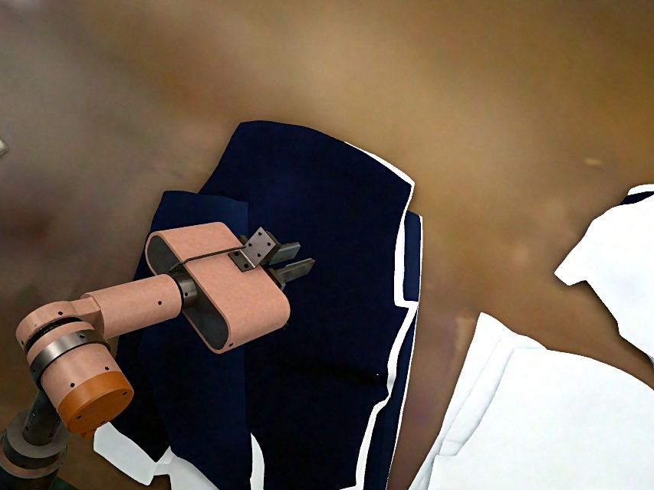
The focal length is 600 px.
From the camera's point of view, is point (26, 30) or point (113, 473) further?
point (26, 30)

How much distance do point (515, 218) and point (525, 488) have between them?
1.222 ft

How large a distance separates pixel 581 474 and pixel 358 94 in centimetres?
61.5

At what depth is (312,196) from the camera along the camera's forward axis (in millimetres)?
832

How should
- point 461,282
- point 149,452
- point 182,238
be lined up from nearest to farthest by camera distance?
point 182,238 → point 149,452 → point 461,282

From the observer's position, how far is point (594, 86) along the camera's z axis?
2.918ft

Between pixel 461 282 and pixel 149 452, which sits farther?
pixel 461 282

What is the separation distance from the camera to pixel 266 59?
87.3 cm

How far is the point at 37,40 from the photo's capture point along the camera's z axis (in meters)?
0.86

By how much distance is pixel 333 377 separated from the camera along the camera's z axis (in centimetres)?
80.5

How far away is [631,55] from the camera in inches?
35.35

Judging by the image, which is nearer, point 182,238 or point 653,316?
point 182,238

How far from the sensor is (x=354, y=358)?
79.5 centimetres

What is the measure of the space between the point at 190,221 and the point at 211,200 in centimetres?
3.9

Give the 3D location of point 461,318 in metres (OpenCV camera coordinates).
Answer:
(0.190, 0.103, 0.838)

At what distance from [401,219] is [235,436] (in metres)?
0.37

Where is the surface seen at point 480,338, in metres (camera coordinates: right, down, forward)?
(0.215, 0.131, 0.833)

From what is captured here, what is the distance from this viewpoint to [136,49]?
86.6cm

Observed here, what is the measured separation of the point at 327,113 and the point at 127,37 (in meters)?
0.31

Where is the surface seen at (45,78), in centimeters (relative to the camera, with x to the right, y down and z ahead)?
(-39.7, -23.5, 85.5)

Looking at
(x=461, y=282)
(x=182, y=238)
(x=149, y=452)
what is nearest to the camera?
(x=182, y=238)

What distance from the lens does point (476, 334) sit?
834mm

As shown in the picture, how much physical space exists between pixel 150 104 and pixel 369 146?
1.039ft
